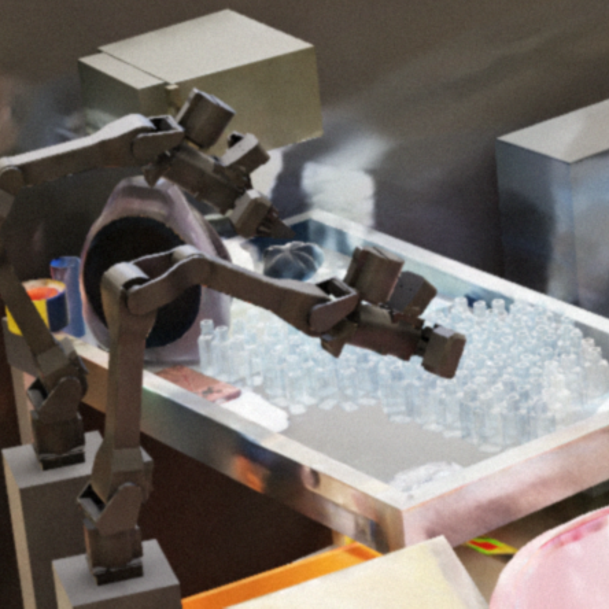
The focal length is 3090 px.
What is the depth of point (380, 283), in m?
4.007
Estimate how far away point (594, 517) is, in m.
4.087
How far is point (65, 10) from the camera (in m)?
4.677
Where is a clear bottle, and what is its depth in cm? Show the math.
Location: (397, 388)
Edge pixels: (396, 365), (401, 422)
Span in the image = √((401 − 396)² + (422 − 365)²) = 57 px
Real span ≈ 8.2 cm
Depth = focal length × real span ÷ span in the image = 3090 × 8.2 ÷ 57 = 444.5 cm
